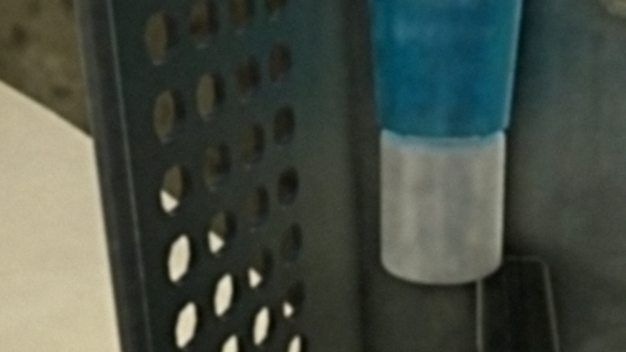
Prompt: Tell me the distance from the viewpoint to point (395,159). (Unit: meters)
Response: approx. 0.146 meters

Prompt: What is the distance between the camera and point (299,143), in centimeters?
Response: approx. 14.8 centimeters

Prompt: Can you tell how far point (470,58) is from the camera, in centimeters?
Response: approx. 13.9 centimeters

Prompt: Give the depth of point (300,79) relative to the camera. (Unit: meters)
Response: approx. 0.147 meters

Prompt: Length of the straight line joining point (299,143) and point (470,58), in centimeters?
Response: approx. 2.6 centimeters

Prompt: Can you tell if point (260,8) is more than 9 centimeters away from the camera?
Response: yep

